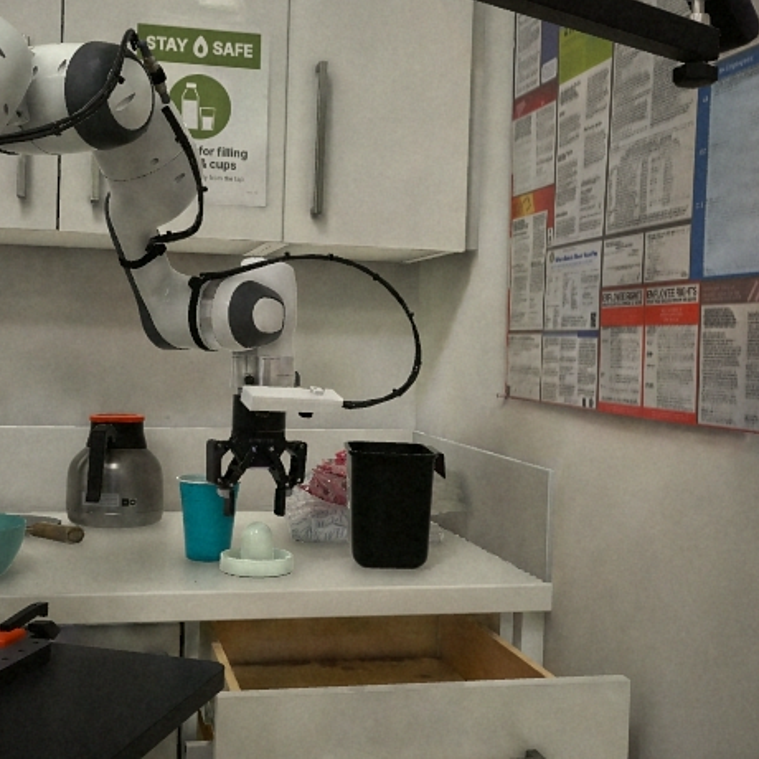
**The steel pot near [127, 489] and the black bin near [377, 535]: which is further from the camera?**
steel pot

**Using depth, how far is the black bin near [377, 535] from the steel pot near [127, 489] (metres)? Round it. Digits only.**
0.5

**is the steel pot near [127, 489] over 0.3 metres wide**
no

